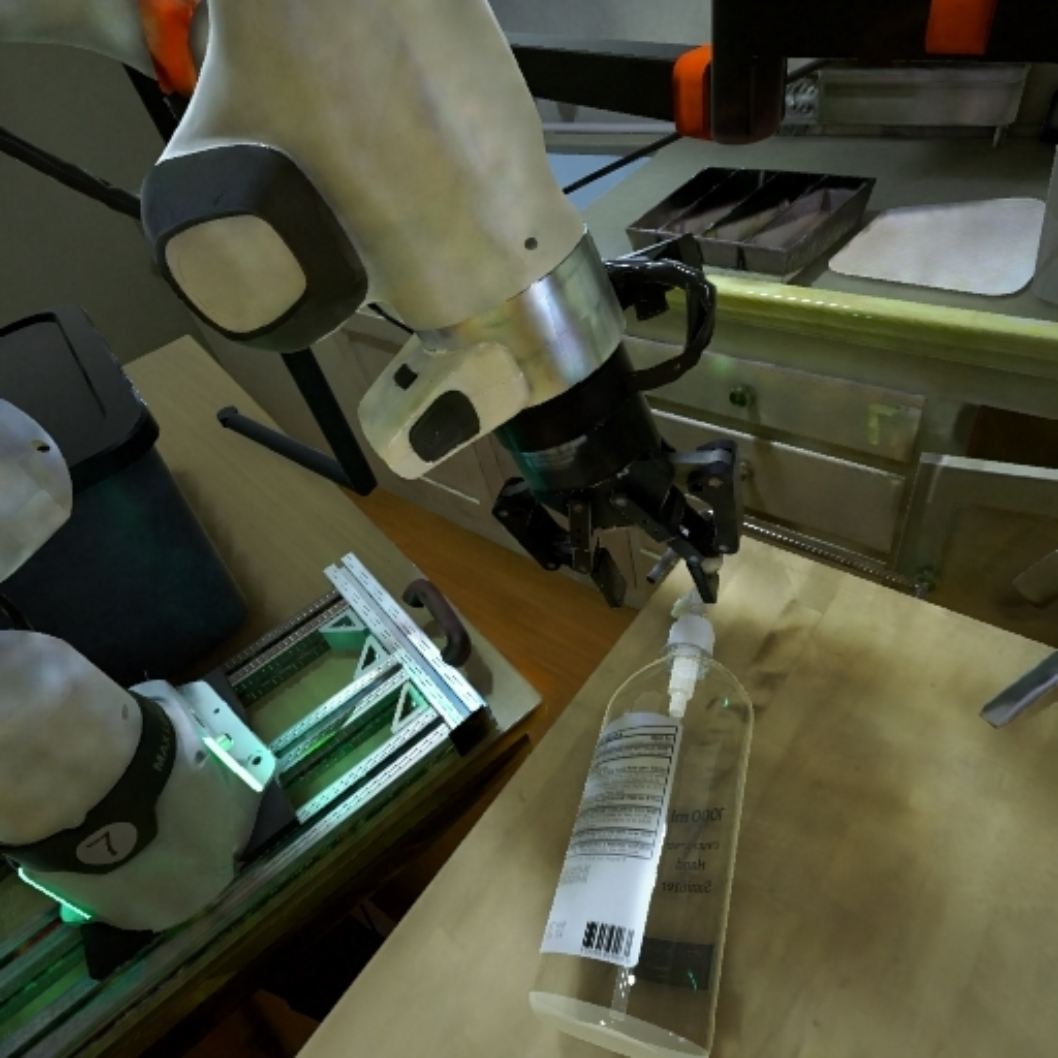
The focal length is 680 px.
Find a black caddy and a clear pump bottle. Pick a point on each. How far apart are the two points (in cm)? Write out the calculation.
Black caddy: at (738, 236), depth: about 94.8 cm
Clear pump bottle: at (645, 842), depth: about 32.8 cm
Offset in the image plane: about 61.1 cm
Depth offset = 94.8 - 32.8 = 62.0 cm
Distance = sqrt(offset in the image plane^2 + depth offset^2) = sqrt(61.1^2 + 62.0^2) = 87.0 cm
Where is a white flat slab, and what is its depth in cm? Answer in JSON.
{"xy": [959, 234], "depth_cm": 83.5}
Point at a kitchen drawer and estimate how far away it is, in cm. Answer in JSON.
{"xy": [775, 401], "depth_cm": 94.8}
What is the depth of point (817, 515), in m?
1.041
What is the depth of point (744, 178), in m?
1.003
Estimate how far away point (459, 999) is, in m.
0.370
